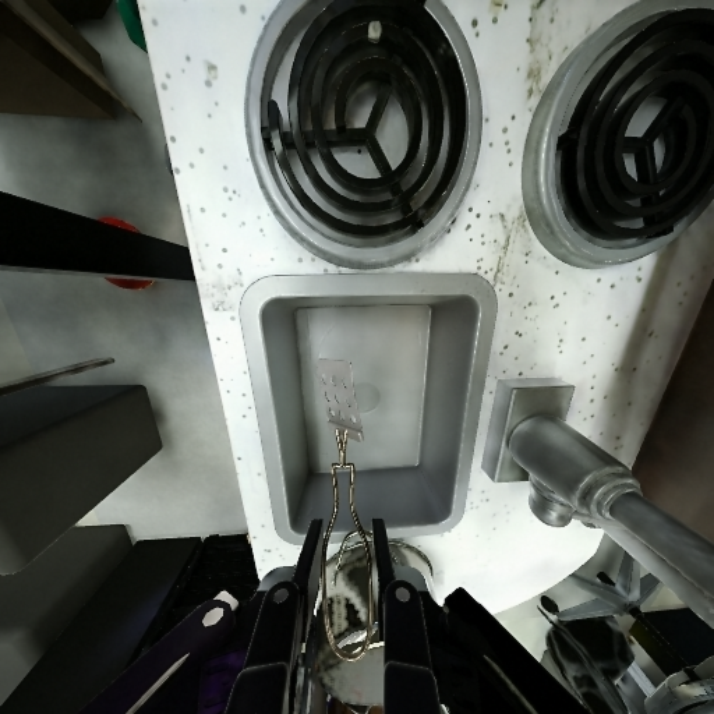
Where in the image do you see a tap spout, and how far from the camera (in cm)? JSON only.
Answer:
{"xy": [631, 512], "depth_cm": 11.2}

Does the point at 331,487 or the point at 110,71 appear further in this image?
the point at 110,71

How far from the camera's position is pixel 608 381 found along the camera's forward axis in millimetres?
187

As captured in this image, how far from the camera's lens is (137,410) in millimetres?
694

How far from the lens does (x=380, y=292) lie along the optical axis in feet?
0.496

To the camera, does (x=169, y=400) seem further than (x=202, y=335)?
Yes

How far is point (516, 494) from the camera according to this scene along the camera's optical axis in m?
0.218

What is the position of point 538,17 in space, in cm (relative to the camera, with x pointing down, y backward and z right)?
(-18.5, -11.8, 9.9)

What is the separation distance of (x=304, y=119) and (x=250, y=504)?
11.28 inches

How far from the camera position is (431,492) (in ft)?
0.808

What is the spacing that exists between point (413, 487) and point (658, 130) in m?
0.333

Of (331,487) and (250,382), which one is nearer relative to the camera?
(250,382)

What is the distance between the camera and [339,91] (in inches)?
4.23

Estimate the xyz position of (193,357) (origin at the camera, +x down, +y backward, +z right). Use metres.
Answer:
(0.002, -0.720, -0.547)

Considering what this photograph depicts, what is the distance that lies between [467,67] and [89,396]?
102.1 cm

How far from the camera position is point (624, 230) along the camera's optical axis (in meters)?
0.136

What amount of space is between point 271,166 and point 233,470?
1023 millimetres

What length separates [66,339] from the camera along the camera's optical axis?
2.224ft
